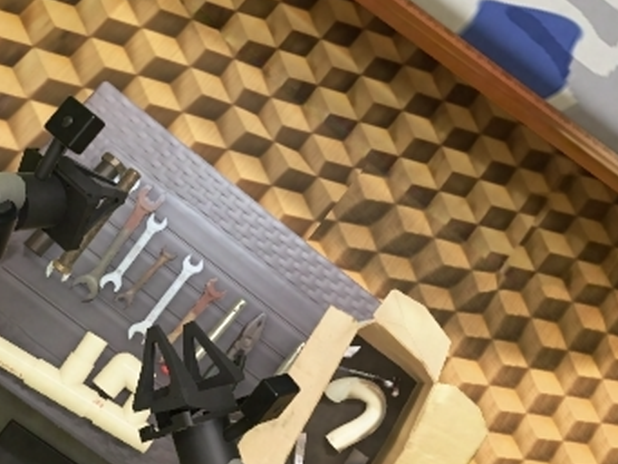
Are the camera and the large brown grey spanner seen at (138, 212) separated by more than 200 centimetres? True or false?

false

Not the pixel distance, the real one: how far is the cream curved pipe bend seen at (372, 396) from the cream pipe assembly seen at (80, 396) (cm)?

39.9 centimetres

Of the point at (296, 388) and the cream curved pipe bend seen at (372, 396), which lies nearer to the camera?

I'd say the point at (296, 388).

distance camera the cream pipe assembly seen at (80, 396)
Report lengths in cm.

It's 105.9 centimetres away.

